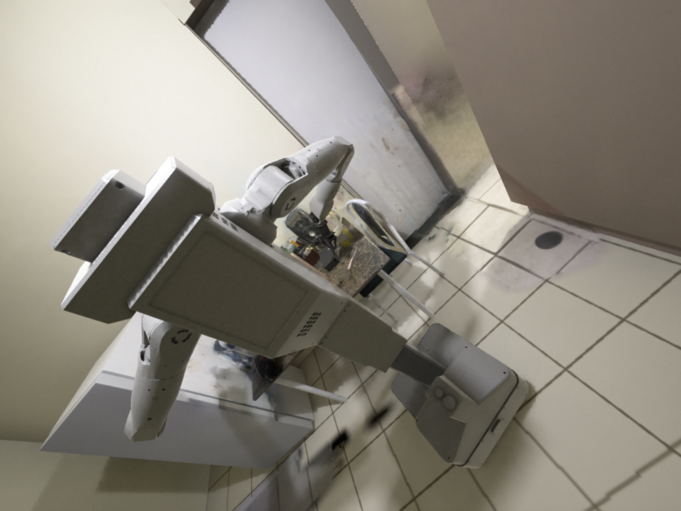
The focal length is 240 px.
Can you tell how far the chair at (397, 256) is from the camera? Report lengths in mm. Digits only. 1681
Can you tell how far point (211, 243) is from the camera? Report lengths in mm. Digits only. 395
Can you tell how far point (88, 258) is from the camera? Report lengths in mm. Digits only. 353
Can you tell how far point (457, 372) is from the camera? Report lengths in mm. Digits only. 1067
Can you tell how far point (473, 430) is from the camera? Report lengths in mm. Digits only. 983
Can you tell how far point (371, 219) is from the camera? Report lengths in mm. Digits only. 1576
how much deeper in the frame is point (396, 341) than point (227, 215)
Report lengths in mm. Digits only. 380
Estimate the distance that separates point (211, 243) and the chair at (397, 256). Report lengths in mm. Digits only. 1426
